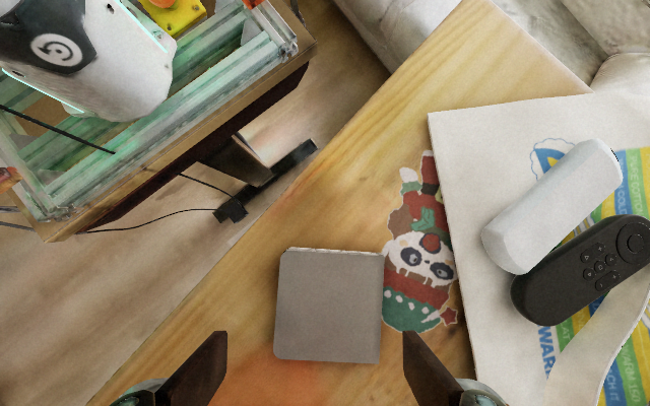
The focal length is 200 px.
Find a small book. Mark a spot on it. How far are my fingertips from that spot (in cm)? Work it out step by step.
Where the fingertips would meet: at (316, 334), depth ~ 11.3 cm
Small book: at (310, 322), depth ~ 13.5 cm
Forward = object depth - fingertip depth = 13.5 - 11.3 = 2.2 cm
Right of the fingertips ~ -0.5 cm
Down from the fingertips ~ 0.6 cm
Total distance = sqrt(forward**2 + right**2 + down**2) = sqrt(2.2**2 + (-0.5)**2 + 0.6**2) = 2.3 cm
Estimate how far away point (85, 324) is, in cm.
103.8
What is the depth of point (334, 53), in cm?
115.9
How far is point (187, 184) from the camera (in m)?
1.09
